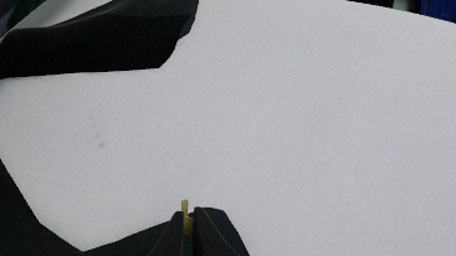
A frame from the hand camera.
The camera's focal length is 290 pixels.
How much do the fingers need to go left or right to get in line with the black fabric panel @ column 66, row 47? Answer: 18.2 cm left.
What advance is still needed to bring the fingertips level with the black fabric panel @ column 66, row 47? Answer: Approximately 32.4 cm.
